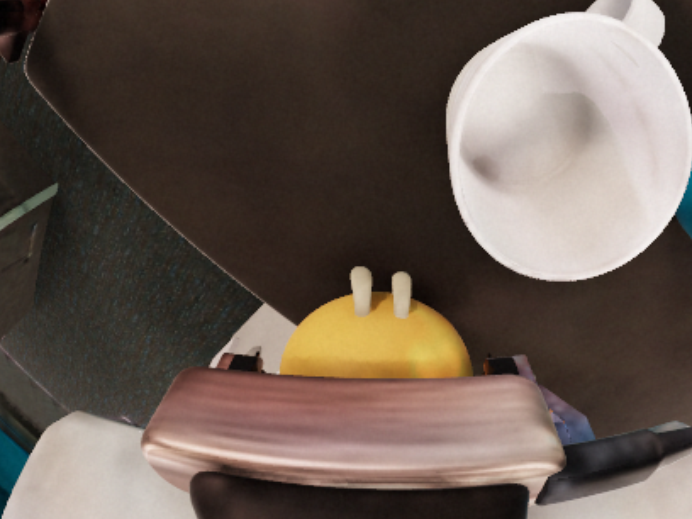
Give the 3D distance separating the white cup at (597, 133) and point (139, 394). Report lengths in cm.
150.3 cm

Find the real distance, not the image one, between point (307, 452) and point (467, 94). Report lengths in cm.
7.2 cm

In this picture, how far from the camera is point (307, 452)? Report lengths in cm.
6.2 cm

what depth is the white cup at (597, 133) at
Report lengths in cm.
10.3 cm

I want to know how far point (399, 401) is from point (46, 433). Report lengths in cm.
10.9 cm

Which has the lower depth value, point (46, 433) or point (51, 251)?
point (46, 433)

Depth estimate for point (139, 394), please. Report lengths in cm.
122.3 cm

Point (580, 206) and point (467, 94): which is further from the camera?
point (580, 206)

